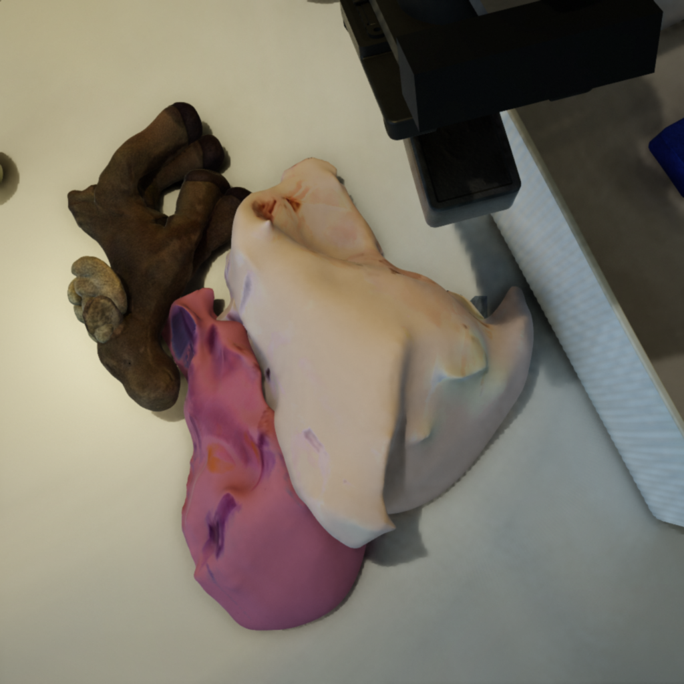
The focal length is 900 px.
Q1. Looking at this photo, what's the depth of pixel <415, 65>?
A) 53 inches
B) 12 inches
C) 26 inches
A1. B

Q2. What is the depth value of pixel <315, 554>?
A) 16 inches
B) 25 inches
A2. B

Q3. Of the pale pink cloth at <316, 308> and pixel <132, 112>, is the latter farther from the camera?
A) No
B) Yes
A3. B

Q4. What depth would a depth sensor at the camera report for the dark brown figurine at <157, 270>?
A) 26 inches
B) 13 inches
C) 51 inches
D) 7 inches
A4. A

